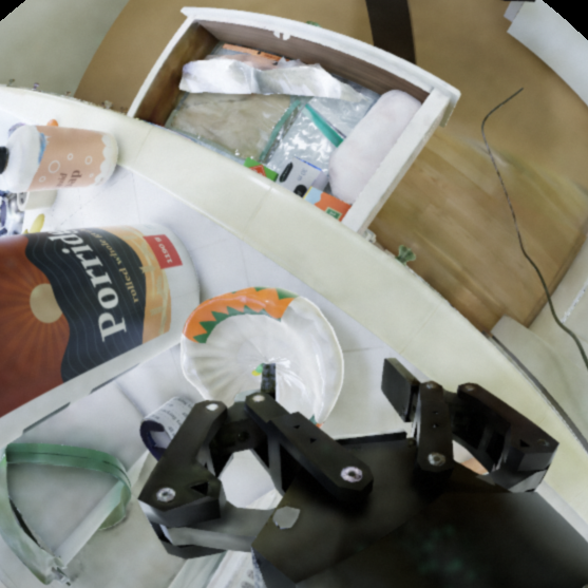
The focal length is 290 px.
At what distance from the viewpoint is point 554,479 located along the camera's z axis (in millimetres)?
175

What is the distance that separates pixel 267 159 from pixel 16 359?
1.335 feet

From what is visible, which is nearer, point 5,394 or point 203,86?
point 5,394

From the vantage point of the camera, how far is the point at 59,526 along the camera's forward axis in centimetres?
15.0

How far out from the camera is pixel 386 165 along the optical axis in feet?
0.969

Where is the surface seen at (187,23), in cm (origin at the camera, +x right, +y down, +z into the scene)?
(-16.7, -46.6, 32.5)

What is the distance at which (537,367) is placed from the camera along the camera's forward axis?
0.591 meters

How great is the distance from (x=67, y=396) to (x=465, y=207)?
1182 mm

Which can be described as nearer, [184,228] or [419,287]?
[419,287]

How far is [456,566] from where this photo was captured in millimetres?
22

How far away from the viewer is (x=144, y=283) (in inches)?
7.56

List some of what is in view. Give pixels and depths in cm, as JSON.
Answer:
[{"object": "crumpled silver foil", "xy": [248, 67], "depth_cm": 36.0}, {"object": "orange label soap bottle", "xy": [45, 156], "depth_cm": 17.6}, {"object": "open drawer", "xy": [335, 52], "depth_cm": 29.1}]

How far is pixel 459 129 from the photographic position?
34.75 inches

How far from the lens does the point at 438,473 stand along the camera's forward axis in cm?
6.1

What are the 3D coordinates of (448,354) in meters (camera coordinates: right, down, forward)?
(0.120, 0.043, 0.202)

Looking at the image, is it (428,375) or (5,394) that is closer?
(5,394)

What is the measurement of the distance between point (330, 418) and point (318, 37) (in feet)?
1.485

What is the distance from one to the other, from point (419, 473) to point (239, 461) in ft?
0.921
